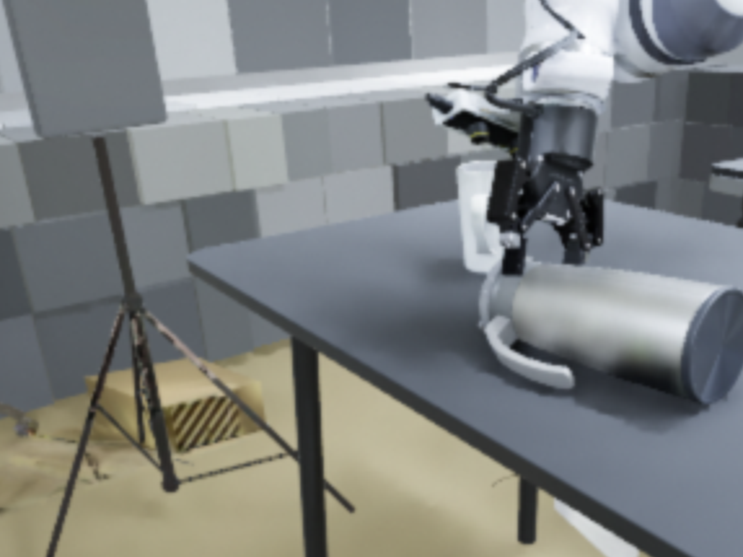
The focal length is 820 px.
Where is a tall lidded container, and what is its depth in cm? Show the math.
Position in the image: (622, 343)
Opposite edges: (613, 375), (625, 272)
Span in pixels = √((625 - 613)² + (375 - 272)²) = 104 px
Actual span ≈ 8.8 cm
Distance = focal length · actual span / span in pixels = 820 · 8.8 / 104 = 69.4 cm
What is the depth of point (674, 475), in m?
0.58
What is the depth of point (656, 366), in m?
0.66
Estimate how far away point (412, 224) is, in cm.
128.9
